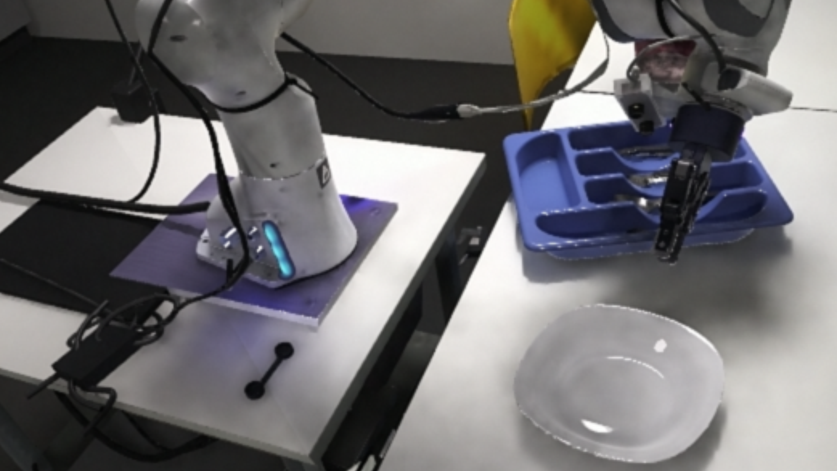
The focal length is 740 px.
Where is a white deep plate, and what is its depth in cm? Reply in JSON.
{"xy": [585, 384], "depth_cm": 84.4}
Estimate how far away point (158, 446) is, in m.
1.275
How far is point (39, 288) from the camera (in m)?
1.023
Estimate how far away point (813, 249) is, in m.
0.966
